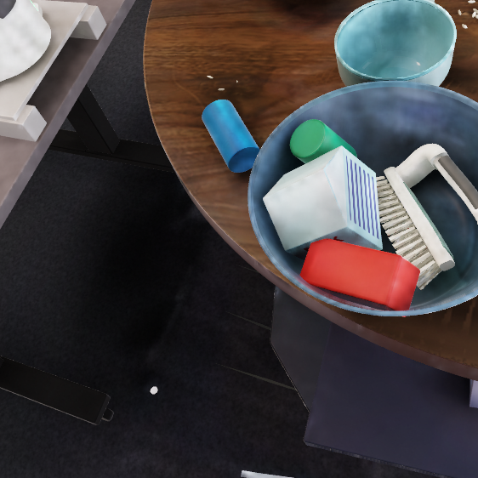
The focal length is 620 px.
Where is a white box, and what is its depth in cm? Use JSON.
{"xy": [332, 190], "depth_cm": 38.0}
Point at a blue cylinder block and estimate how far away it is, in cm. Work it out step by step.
Pixel: (244, 153)
Edge pixels: (212, 102), (249, 169)
Span in the image = √((249 - 212)² + (169 - 102)²) = 77 px
Physical span ≈ 6.6 cm
Distance = focal length · physical span / span in the image = 620 · 6.6 / 77 = 53.1 cm
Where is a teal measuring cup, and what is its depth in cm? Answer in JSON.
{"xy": [420, 54], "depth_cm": 51.6}
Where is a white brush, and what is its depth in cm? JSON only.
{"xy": [407, 239], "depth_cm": 39.8}
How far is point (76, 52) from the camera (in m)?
1.04
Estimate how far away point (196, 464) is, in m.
1.42
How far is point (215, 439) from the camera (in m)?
1.44
